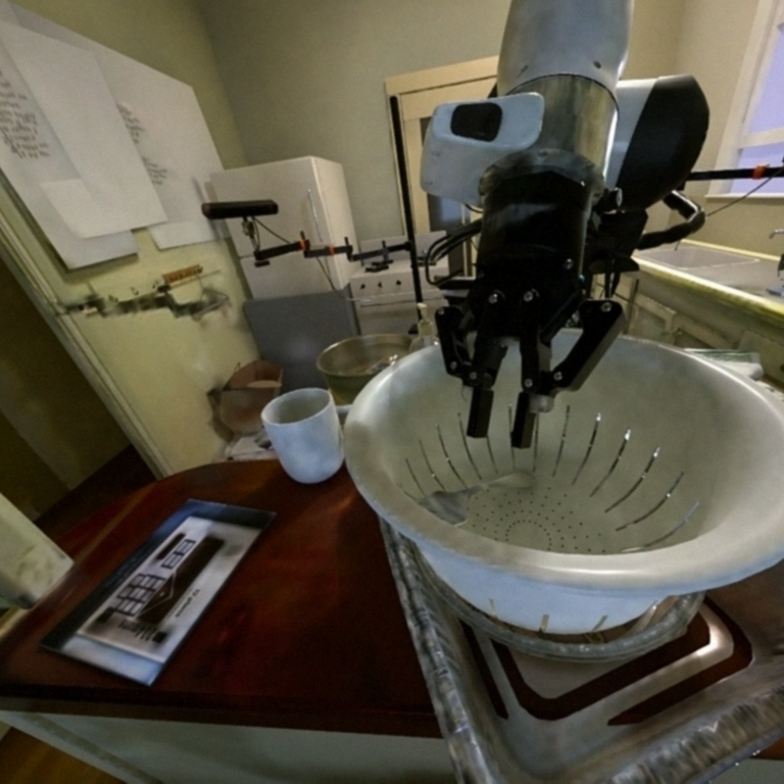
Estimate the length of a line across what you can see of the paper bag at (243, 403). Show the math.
Actual span ~ 53.7 cm
Edge pixels: (230, 429), (267, 361)
Span in the image = sqrt((267 - 230)**2 + (429 - 361)**2) = 77 px
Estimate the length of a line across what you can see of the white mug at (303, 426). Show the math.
Actual span ~ 11.3 cm
Edge pixels: (296, 479), (309, 389)
Span in the image = sqrt((309 - 296)**2 + (479 - 389)**2) = 91 px
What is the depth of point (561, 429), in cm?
34.3
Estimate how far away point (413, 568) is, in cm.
24.9
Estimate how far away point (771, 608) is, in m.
0.225
